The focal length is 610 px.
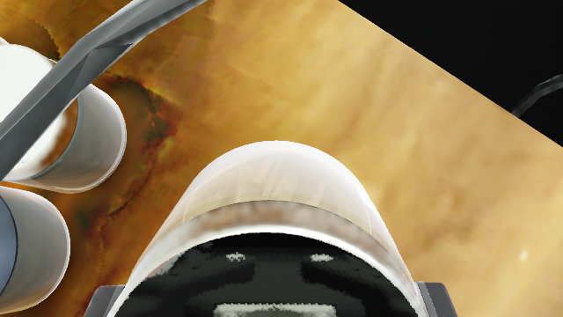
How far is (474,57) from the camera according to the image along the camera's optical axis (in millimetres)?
1068

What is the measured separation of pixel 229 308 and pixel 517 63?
104.7cm

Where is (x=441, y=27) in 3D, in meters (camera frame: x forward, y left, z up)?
(1.084, -0.286, 0.234)

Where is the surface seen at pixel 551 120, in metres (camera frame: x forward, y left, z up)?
(1.036, -0.462, 0.066)

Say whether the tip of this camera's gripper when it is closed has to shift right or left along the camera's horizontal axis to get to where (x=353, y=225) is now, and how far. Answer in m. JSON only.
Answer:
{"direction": "right", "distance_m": 0.018}

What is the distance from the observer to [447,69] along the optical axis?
1074mm

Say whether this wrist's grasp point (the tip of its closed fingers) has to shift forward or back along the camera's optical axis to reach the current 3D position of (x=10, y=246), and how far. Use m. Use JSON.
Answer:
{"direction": "forward", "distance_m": 0.167}

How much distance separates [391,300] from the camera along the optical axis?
0.381ft

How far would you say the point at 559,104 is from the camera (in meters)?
1.036

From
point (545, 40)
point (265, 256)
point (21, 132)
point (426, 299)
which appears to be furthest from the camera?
point (545, 40)

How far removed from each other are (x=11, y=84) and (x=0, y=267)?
9.5cm

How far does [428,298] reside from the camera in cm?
13.6

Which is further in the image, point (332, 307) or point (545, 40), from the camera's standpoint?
point (545, 40)

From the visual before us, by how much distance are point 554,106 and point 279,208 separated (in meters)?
1.030

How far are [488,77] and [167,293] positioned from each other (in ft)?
3.392

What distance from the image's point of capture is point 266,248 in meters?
0.114

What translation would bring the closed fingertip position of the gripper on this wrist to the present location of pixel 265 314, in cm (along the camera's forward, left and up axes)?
(-3.9, 0.1, 0.5)

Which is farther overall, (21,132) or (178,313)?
(178,313)

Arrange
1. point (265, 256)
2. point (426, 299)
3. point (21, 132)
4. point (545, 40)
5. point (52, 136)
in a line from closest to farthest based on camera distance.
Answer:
point (21, 132)
point (265, 256)
point (426, 299)
point (52, 136)
point (545, 40)

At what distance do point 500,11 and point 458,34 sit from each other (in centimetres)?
8.2

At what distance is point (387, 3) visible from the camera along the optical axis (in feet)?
3.624

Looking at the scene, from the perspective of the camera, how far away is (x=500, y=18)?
106.8 centimetres

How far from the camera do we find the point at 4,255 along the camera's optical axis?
0.317 metres

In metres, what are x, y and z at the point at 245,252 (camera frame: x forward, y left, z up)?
(0.115, 0.007, -0.018)

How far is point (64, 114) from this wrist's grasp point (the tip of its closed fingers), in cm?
20.2

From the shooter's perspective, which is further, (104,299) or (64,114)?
(64,114)

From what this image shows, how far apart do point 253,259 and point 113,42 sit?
5.3cm
